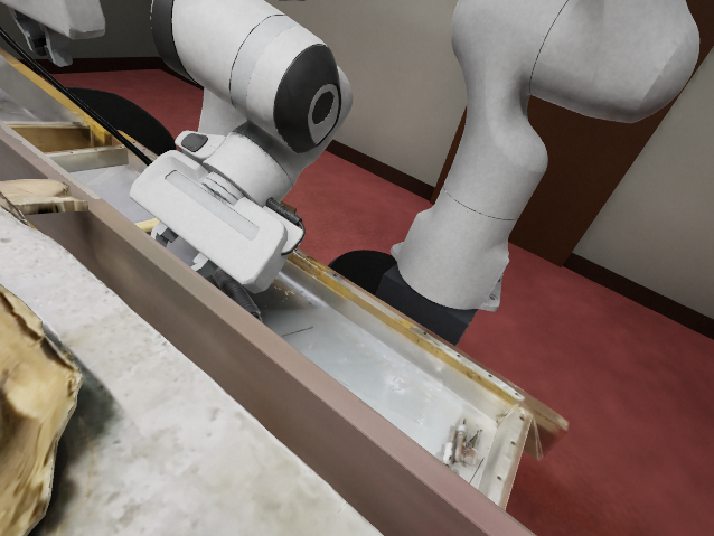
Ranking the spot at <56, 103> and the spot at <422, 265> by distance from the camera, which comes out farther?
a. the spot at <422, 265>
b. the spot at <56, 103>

b.

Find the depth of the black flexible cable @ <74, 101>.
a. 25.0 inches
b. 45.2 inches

a.

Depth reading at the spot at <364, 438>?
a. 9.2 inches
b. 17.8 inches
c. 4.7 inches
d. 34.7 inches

a.

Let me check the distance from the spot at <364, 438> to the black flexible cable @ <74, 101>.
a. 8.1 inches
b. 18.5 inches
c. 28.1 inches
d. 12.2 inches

c.

